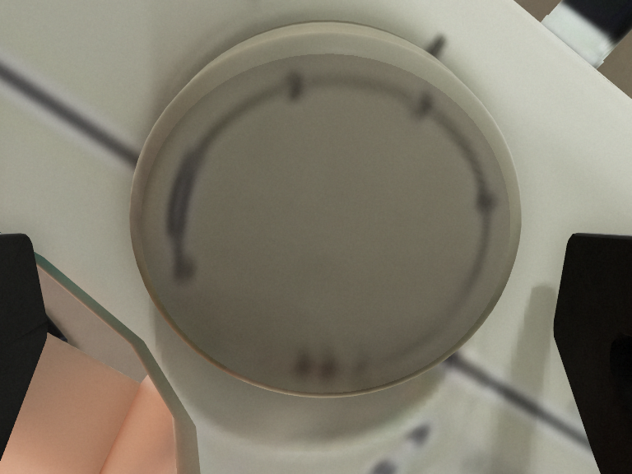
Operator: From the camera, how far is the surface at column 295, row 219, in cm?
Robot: About 6.4 centimeters
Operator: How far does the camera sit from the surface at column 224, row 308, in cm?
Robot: About 6.9 centimeters
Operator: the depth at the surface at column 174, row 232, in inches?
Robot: About 2.6 inches
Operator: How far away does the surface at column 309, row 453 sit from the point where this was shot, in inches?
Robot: About 3.8 inches
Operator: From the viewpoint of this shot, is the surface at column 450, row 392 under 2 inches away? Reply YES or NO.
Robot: NO
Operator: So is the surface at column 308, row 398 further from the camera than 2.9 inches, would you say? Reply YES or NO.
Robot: YES
